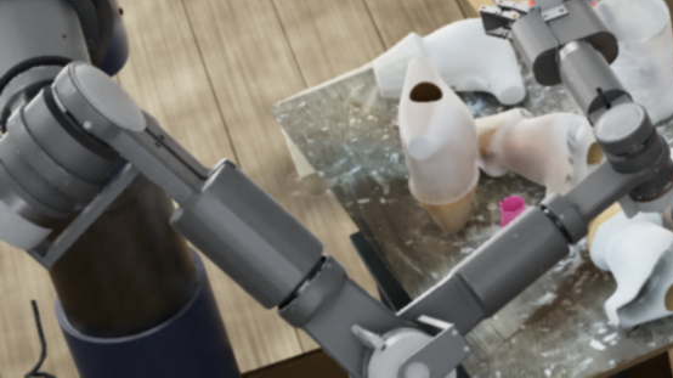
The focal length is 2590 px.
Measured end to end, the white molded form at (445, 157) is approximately 0.2 metres.
